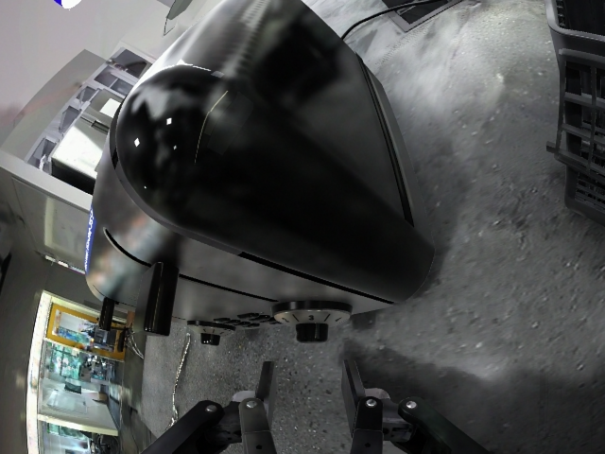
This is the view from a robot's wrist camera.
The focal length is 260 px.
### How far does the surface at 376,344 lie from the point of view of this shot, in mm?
Somewhere near 170 millimeters.

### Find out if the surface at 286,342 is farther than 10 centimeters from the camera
Yes.

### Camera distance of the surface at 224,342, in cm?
Roughly 30.6 centimeters from the viewpoint.

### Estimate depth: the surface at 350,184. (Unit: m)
Somewhere near 0.092 meters.

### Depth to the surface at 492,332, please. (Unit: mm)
The surface at 492,332 sits about 118 millimeters away.

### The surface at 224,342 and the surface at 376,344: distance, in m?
About 0.214 meters.

